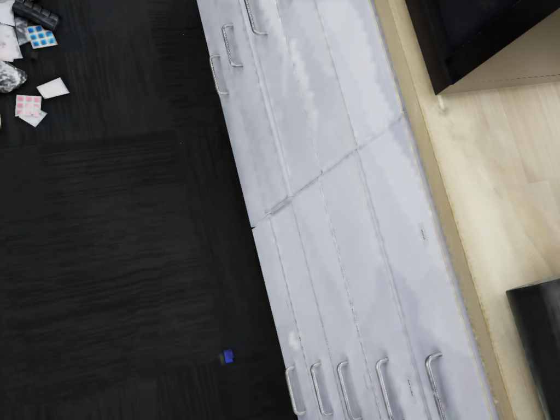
Query: What's the z-distance of the counter drawer at pixel [360, 398] from the camera? Report lengths in m. A rough figure will do. Number only.
Result: 1.1
Query: Estimate the extra distance from the camera to the point at [248, 415] compared with the point at [489, 389]. Report lengths in m. A rough figure will do. Number only.
Result: 0.7
Query: Estimate the camera's range to the point at [466, 153]. Report lengths in m. A rough figure will do. Number only.
Result: 0.9
Query: The counter drawer at pixel [360, 398] is how far from the point at [248, 415]? Report lengths in m. A rough figure will do. Number only.
Result: 0.5
Query: Estimate depth: the point at [104, 206]. Report lengths in m. A rough figure will do. Number only.
Result: 1.5
Query: What's the camera depth reading for the point at [124, 69]? Report lengths in m. A rough figure will do. Number only.
Result: 1.6
Query: What's the distance from my viewpoint to the point at [272, 287]? Report lengths in m. A rough figure will do. Number only.
Result: 1.4
